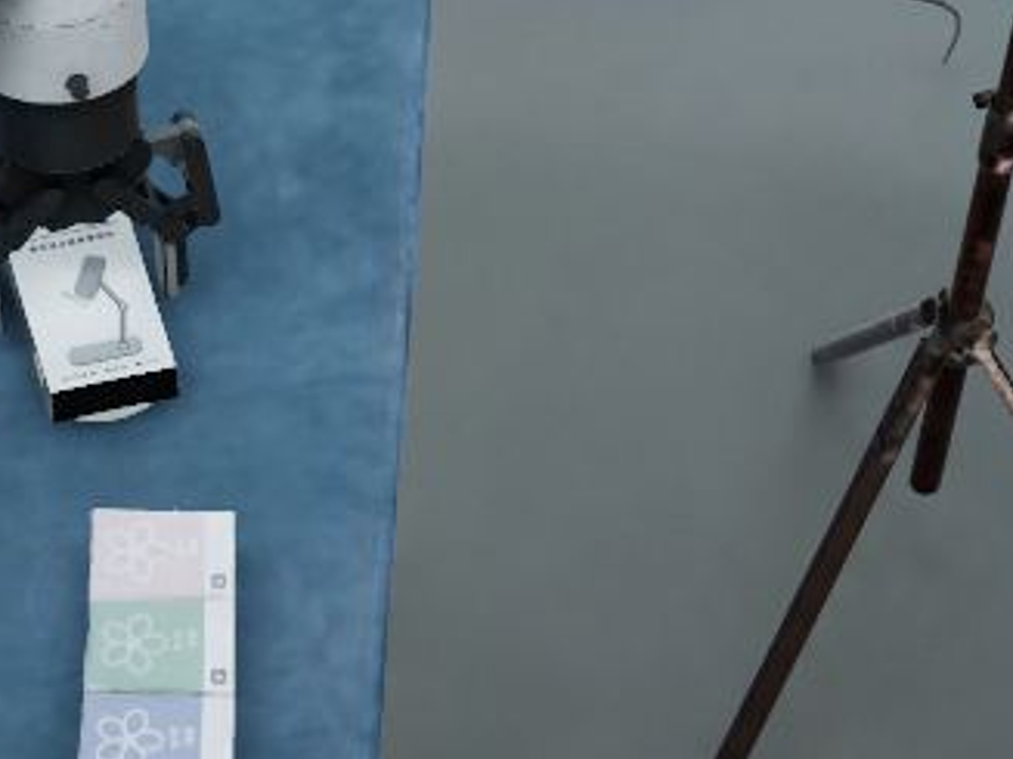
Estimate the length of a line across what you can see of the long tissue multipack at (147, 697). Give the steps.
Physical size ~ 7.0 cm
Endpoints: (84, 697), (232, 697)
Size in the image = 232 - 84 = 148 px
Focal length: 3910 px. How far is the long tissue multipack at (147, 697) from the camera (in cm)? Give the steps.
Depth = focal length * physical size / size in the image = 3910 * 7.0 / 148 = 184.9 cm
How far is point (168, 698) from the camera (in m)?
1.859
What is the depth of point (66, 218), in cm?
198.5
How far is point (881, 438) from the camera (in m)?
2.509
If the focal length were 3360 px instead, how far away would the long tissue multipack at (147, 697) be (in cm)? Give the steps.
Depth = focal length * physical size / size in the image = 3360 * 7.0 / 148 = 158.9 cm
